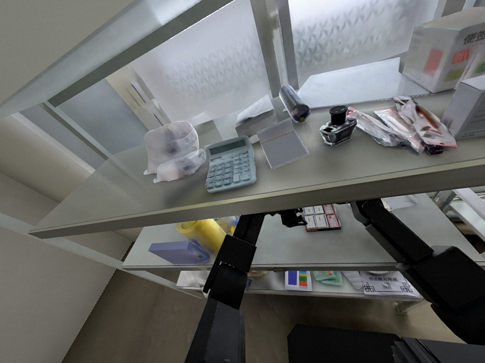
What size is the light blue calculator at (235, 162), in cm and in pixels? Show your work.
True span ≈ 12.1 cm
Opposite edges: (208, 168), (254, 159)
Span in pixels = √((254 - 208)² + (168 - 159)²) = 47 px
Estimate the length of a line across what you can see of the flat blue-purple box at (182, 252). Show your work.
True span ≈ 22.1 cm
Opposite edges: (152, 252), (204, 252)
Span in pixels = 204 - 152 = 52 px
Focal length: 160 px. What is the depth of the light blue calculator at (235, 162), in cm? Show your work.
Distance = focal length · true span / span in pixels = 160 · 12.1 / 47 = 41.2 cm
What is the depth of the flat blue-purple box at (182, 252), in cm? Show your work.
Distance = focal length · true span / span in pixels = 160 · 22.1 / 52 = 68.0 cm
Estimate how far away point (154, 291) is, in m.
1.71
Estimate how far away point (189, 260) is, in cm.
71.7
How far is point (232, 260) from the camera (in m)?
0.46
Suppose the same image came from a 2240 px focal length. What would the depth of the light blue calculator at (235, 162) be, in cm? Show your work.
Distance = focal length · true span / span in pixels = 2240 · 12.1 / 47 = 576.7 cm
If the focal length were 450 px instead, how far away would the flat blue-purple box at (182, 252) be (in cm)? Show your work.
Distance = focal length · true span / span in pixels = 450 · 22.1 / 52 = 191.2 cm
